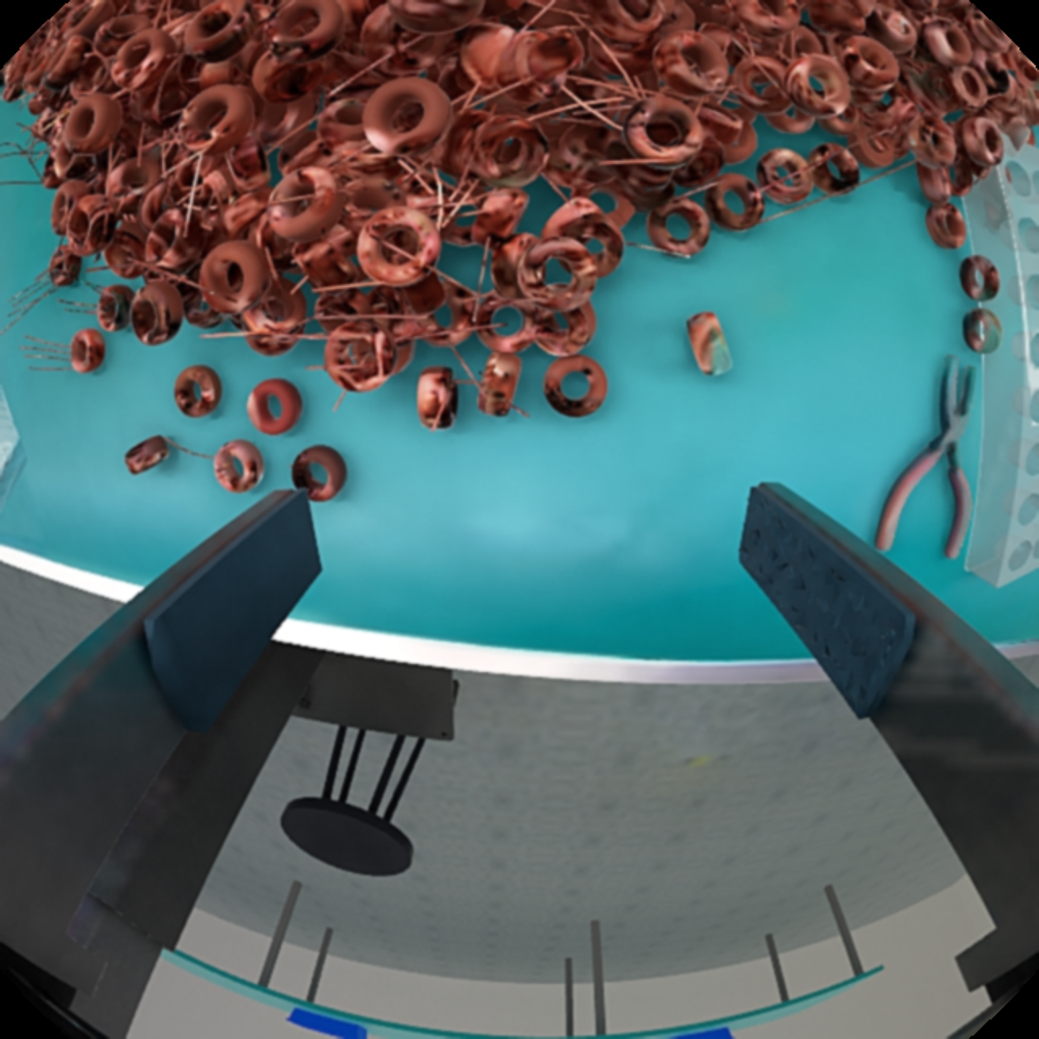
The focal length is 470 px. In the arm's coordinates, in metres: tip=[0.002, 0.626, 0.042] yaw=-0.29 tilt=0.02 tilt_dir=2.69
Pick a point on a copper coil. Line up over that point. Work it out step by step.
Copper coil: pixel (116, 320)
Going straight down, the gripper lands at: (531, 424)
Offset right in the picture ≈ -0.219 m
Offset up in the picture ≈ 0.078 m
Picture right, in the arm's axes = (cos(yaw), sin(yaw)) = (cos(-0.29), sin(-0.29)) = (0.958, -0.286)
Picture up, in the arm's axes = (-sin(yaw), cos(yaw)) = (0.286, 0.958)
Move = offset right × picture right + offset up × picture up = -0.219 × (0.958, -0.286) + 0.078 × (0.286, 0.958) = (-0.187, 0.137) m
Target = tip + move = (0.002, 0.626) + (-0.187, 0.137) = (-0.185, 0.763) m
Length of the move = √((-0.187)² + 0.137²) = 0.232 m
Lined up to begin with (within 0.02 m)? 0.232 ≥ 0.02, so no
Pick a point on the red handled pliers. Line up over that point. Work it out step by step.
Red handled pliers: pixel (887, 525)
Going straight down, the gripper lands at: (531, 424)
Offset right in the picture ≈ 0.195 m
Offset up in the picture ≈ -0.046 m
Picture right, in the arm's axes = (cos(yaw), sin(yaw)) = (cos(-0.29), sin(-0.29)) = (0.958, -0.286)
Picture up, in the arm's axes = (-sin(yaw), cos(yaw)) = (0.286, 0.958)
Move = offset right × picture right + offset up × picture up = 0.195 × (0.958, -0.286) + (-0.046) × (0.286, 0.958) = (0.174, -0.100) m
Target = tip + move = (0.002, 0.626) + (0.174, -0.100) = (0.176, 0.526) m
Length of the move = √(0.174² + (-0.100)²) = 0.201 m
Lined up to begin with (within 0.02 m)? 0.201 ≥ 0.02, so no
